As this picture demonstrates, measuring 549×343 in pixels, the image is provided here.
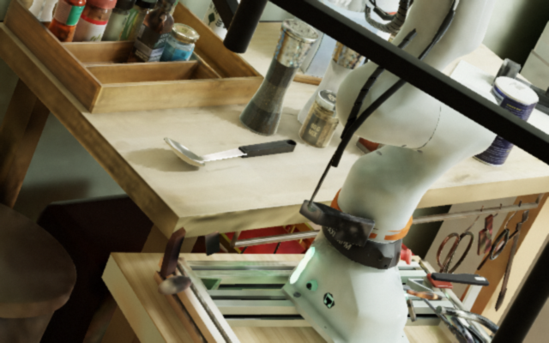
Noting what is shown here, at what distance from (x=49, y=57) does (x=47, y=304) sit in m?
0.395

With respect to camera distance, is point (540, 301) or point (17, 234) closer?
point (540, 301)

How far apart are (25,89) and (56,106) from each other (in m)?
0.198

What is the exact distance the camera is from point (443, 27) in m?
2.211

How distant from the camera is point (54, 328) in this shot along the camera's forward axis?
2851 millimetres

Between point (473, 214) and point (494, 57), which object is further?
point (494, 57)

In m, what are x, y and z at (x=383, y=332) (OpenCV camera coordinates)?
(0.160, 0.235, 2.379)

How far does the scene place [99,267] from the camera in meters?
2.757

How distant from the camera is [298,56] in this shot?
2.645 metres

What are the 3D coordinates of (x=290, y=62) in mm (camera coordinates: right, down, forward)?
(26, -178, 2650)

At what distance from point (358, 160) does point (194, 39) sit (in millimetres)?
461

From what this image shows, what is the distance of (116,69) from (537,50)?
1.317 m

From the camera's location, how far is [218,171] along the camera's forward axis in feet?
8.351

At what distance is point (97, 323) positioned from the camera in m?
2.795

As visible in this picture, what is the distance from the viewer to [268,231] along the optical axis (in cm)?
326.8

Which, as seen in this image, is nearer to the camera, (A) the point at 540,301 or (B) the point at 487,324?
(A) the point at 540,301

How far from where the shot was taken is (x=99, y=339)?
282.2cm
